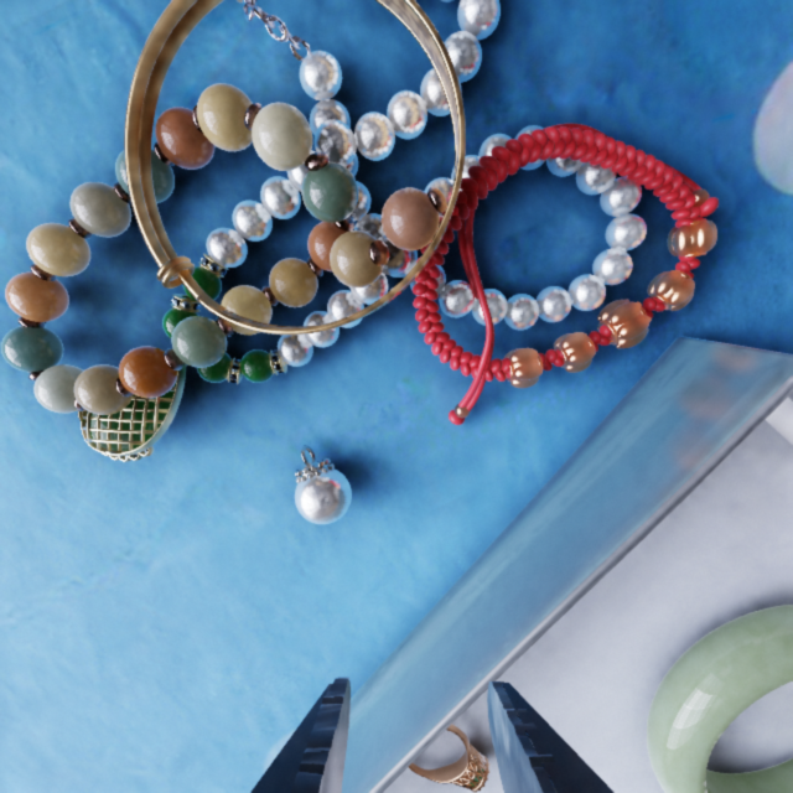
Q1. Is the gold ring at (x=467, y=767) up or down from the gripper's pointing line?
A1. Down.

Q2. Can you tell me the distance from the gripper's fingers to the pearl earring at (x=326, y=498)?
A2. 44 mm.

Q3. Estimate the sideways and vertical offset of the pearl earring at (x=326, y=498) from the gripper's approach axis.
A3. 19 mm to the left; 22 mm up.

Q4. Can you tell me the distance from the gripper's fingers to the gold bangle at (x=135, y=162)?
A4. 102 mm.

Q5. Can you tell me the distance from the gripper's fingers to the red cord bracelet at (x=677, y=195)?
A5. 108 mm.

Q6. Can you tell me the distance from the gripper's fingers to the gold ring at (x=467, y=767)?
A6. 93 mm.

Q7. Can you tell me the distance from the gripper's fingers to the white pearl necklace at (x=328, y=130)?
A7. 97 mm.

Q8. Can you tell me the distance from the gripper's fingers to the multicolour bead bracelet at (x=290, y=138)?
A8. 91 mm.

